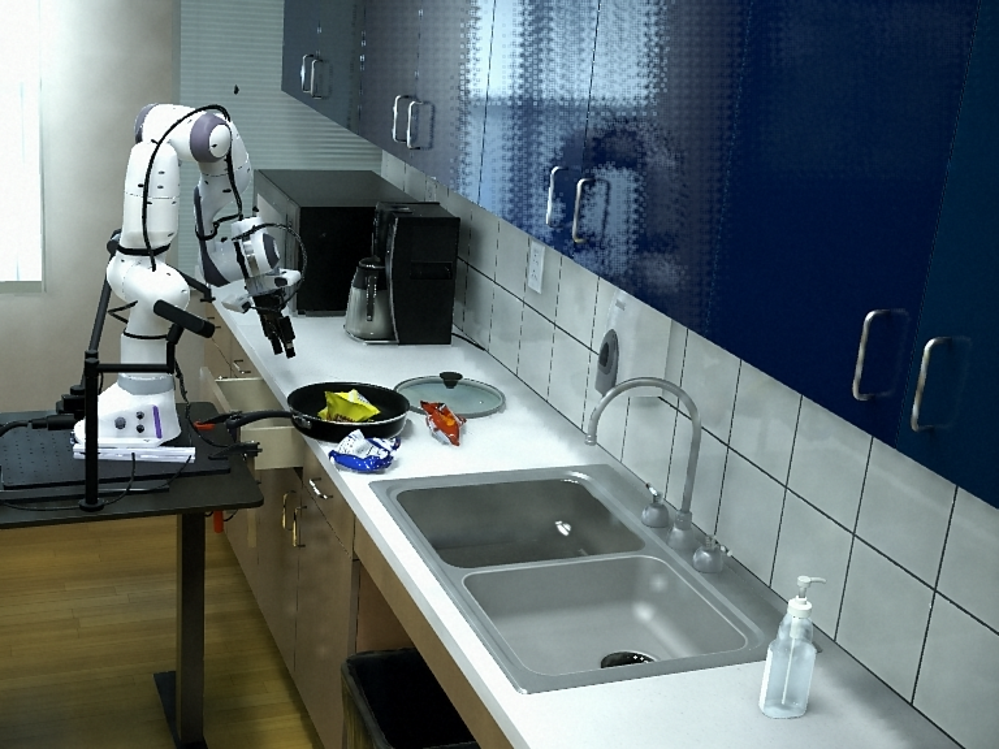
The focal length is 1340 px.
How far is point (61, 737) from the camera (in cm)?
327.7
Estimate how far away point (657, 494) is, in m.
2.649
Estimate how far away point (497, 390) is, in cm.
334.7
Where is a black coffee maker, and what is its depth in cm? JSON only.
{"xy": [422, 246], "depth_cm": 359.6}
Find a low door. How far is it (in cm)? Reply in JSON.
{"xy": [318, 666], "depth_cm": 316.6}
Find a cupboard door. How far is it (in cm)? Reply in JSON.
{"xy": [799, 314], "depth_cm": 169.5}
